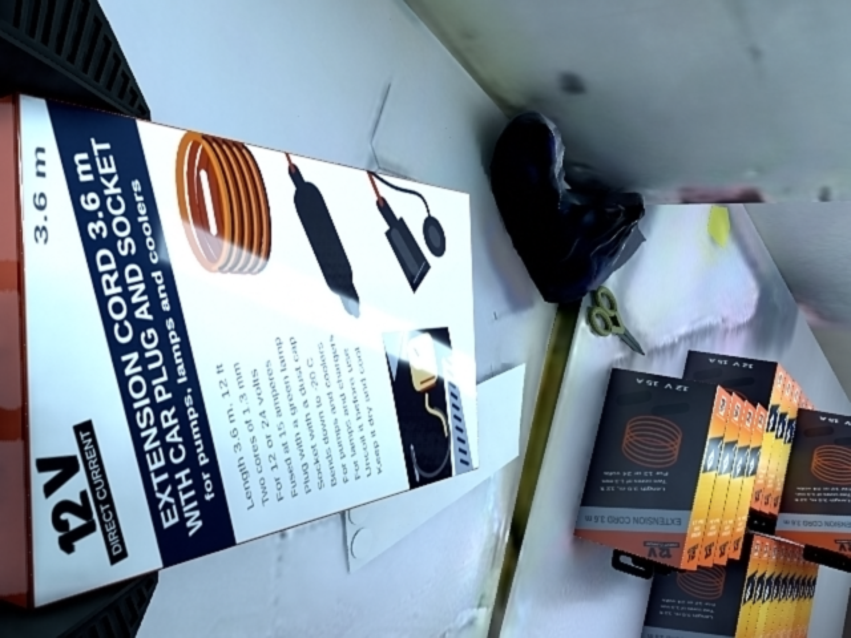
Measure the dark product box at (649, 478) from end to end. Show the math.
Real size ≈ 18.3 cm
Edges: (630, 574), (670, 377)
Apparent size = √((670 - 630)² + (574 - 377)²) = 201 px
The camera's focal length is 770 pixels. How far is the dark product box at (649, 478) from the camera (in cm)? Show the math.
Distance = focal length · real size / apparent size = 770 · 18.3 / 201 = 70.1 cm
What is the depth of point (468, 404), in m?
0.274
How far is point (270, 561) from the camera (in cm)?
42.5
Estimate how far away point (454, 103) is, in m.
0.534
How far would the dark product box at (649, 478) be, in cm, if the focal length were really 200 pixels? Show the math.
Distance = focal length · real size / apparent size = 200 · 18.3 / 201 = 18.2 cm
